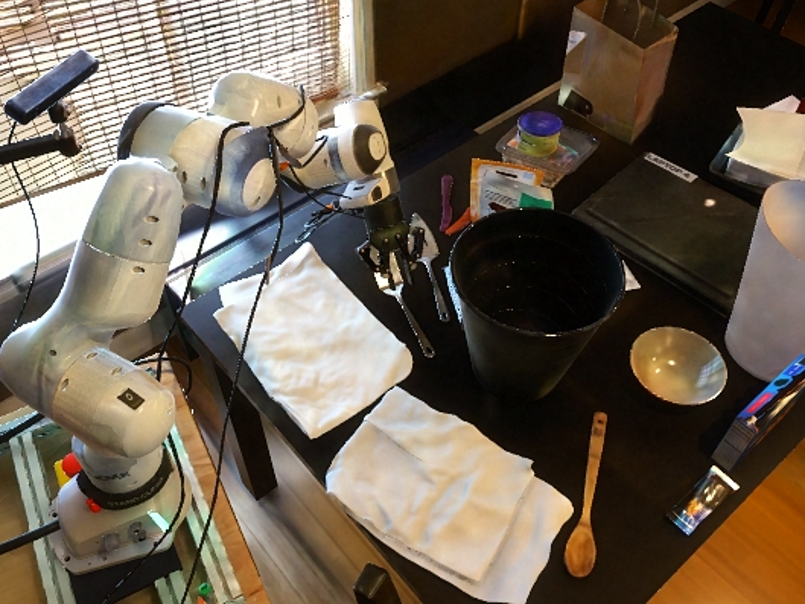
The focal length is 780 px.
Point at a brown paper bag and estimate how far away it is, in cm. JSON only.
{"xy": [636, 40], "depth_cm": 177.7}
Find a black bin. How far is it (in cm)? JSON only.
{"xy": [522, 263], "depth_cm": 139.2}
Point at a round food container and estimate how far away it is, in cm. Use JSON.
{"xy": [537, 122], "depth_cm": 169.4}
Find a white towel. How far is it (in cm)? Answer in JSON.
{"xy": [330, 356], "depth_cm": 145.3}
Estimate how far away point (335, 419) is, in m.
1.357
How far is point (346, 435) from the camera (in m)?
1.353
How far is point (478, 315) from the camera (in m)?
1.175
